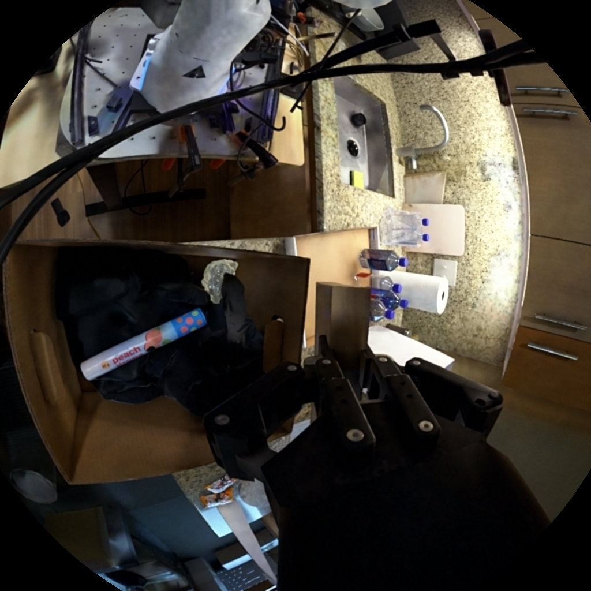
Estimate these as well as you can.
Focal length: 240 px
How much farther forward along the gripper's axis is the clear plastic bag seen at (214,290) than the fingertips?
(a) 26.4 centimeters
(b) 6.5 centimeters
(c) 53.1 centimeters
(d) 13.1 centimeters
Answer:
a
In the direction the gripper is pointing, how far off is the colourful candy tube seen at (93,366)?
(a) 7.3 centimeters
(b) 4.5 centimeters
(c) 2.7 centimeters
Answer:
a
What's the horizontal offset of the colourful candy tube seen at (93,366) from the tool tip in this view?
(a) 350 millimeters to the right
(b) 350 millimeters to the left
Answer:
b
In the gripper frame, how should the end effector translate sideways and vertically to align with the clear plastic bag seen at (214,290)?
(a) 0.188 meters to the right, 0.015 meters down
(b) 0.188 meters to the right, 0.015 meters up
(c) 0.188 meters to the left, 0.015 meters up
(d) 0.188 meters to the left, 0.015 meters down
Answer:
d
